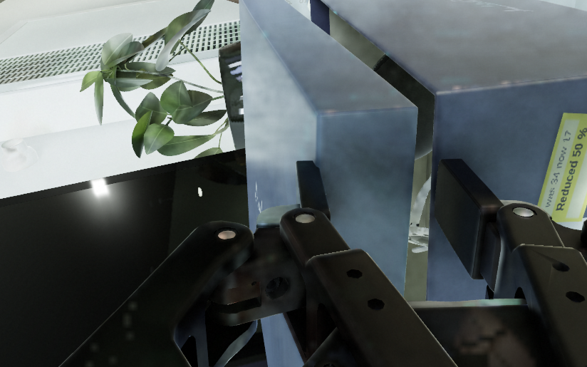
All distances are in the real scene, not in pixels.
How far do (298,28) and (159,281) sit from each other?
203 mm

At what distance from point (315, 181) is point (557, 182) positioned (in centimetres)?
9.4

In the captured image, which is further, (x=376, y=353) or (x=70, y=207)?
(x=70, y=207)

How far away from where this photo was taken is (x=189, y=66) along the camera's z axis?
1.534m

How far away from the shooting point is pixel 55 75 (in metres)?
1.540

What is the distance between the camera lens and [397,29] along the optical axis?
0.803 feet

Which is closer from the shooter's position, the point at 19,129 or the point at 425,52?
the point at 425,52

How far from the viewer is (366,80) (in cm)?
18.0

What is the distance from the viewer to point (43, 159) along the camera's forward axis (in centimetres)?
143.9

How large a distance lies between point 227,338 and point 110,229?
611 mm

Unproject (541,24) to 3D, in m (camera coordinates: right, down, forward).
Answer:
(0.116, -0.075, 0.235)

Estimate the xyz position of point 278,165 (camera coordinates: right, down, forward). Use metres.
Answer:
(-0.007, -0.009, 0.246)

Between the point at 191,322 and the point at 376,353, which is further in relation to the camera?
the point at 191,322

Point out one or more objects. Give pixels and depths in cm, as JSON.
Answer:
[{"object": "potted plant", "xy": [148, 130], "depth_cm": 92.8}]

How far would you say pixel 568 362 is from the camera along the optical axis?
7.4cm

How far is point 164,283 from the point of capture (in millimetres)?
100

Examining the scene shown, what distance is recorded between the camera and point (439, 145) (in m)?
0.169

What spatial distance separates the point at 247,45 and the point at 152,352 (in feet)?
1.020
